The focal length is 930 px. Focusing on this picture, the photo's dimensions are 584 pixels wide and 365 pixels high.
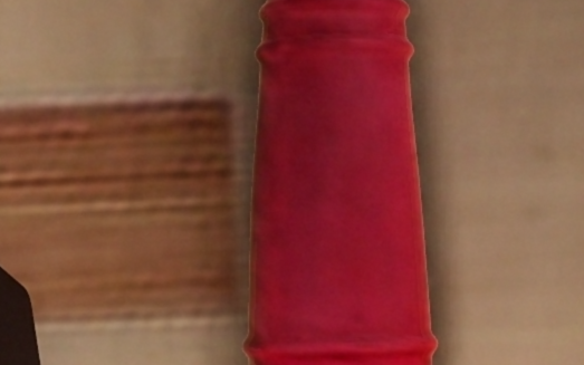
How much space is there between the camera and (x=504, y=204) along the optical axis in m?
0.12

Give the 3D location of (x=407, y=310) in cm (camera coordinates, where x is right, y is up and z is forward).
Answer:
(1.4, -1.5, 11.1)

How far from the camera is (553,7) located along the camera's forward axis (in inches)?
5.01

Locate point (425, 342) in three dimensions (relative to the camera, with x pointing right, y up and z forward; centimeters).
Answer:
(1.6, -1.9, 11.1)

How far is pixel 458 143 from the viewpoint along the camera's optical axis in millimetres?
126

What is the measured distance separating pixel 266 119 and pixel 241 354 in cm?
3.3

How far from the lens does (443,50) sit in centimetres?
12.8

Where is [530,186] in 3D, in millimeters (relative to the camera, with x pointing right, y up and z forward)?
(32, -1, 125)

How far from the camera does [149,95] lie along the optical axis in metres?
0.13

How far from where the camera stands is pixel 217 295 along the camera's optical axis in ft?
0.42

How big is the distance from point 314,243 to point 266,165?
1.2 cm

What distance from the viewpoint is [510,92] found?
12.6 cm

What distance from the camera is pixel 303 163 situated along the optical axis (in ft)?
0.37

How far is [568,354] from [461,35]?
0.150ft

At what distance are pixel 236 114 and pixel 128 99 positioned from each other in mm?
15

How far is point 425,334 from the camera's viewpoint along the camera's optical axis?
0.11 m
